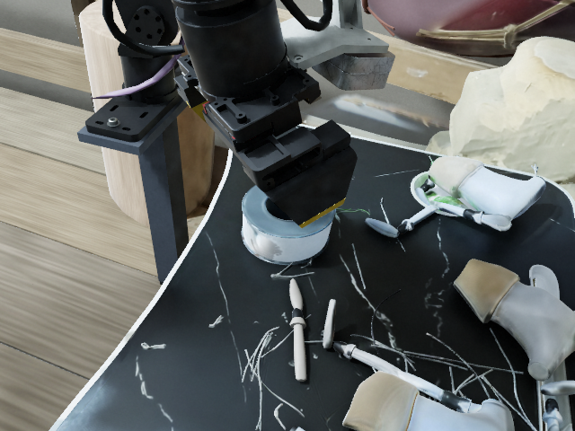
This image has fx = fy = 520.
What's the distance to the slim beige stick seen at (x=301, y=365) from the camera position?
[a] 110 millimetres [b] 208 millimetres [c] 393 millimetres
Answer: [c]
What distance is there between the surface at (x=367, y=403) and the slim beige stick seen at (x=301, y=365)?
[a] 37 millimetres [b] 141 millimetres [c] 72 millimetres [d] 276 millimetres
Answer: [c]
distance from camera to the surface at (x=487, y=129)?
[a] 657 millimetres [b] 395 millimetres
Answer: [a]
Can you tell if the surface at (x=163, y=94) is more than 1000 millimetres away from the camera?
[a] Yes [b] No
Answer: [b]
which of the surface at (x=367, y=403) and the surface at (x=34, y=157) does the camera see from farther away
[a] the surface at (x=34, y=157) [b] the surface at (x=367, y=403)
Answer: [a]
